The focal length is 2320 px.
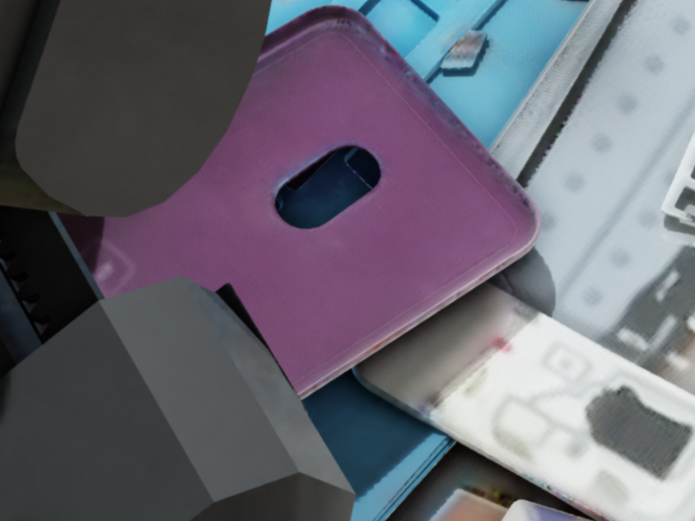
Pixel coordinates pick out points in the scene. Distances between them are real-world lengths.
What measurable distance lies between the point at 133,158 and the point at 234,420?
0.087 metres

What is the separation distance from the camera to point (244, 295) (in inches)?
17.45

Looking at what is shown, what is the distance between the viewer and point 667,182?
46.3 cm

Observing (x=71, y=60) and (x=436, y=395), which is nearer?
(x=71, y=60)

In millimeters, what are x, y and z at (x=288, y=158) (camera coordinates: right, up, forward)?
(-12, 20, 460)

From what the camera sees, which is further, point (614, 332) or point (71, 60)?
point (614, 332)

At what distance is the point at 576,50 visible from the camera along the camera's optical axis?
468mm

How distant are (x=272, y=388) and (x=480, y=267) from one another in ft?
0.451

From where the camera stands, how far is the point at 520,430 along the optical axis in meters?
0.444

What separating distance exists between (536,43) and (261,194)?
72 millimetres

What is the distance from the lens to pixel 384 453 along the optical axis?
0.446 metres

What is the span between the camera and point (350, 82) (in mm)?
470

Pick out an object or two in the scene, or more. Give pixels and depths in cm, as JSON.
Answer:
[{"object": "small chip", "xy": [459, 56], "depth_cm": 48.3}]

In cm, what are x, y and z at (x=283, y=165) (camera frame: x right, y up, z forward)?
(-1.3, 1.9, 45.9)

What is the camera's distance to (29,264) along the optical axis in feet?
1.078

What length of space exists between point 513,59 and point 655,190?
4.5cm

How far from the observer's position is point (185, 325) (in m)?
0.308

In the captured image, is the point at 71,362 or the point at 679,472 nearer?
the point at 71,362
